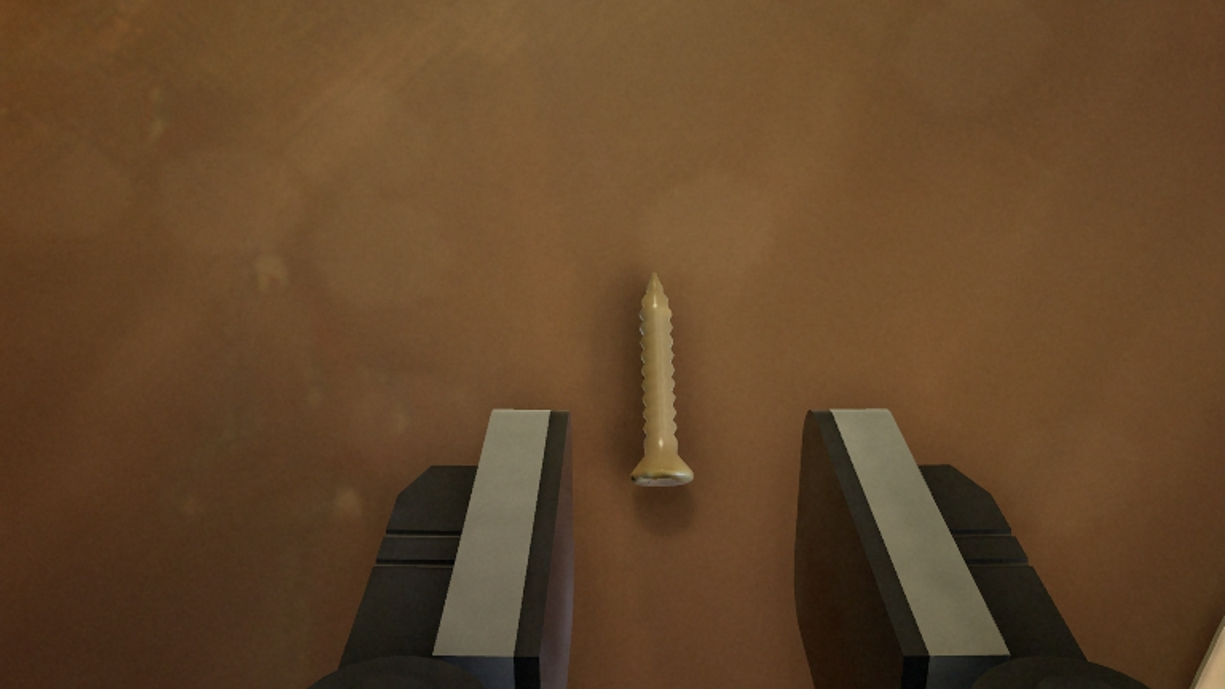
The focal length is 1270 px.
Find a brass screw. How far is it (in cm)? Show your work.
Pixel: (664, 453)
Endpoints: (661, 283), (661, 486)
Span in the image = 486 - 283 = 203 px
Real span ~ 2.4 cm
Distance from the camera = focal length * real span / span in the image = 1270 * 2.4 / 203 = 15.0 cm
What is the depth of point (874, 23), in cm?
15.8
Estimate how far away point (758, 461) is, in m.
0.148
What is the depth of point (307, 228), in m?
0.153
